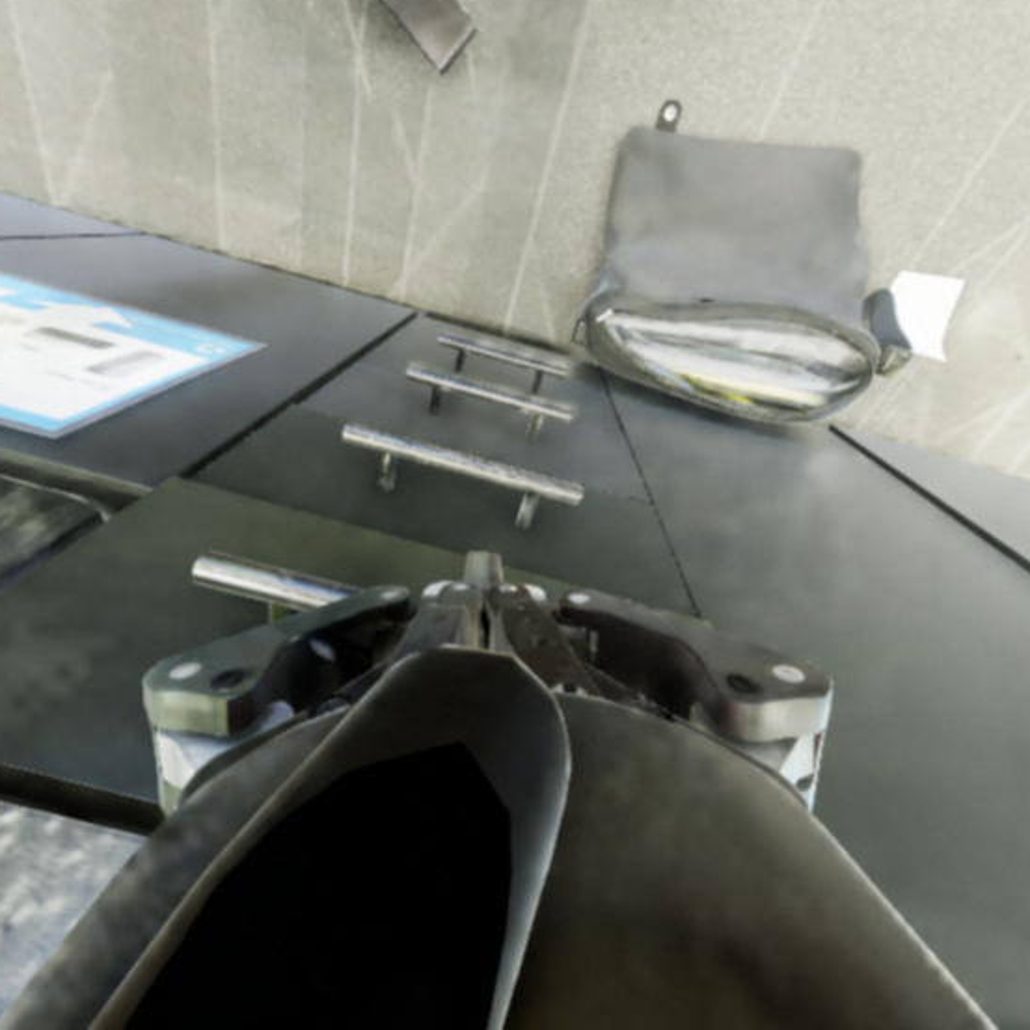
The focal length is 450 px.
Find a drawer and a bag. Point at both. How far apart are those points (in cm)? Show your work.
Drawer: pixel (582, 462), depth ≈ 41.3 cm
Bag: pixel (744, 250), depth ≈ 67.6 cm
Offset in the image plane ≈ 44.9 cm
Depth offset = 67.6 - 41.3 = 26.3 cm
Distance = √(offset in the image plane² + depth offset²) = √(44.9² + 26.3²) = 52.0 cm
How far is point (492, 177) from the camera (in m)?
0.717
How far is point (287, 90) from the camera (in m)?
0.693
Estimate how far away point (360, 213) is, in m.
0.764
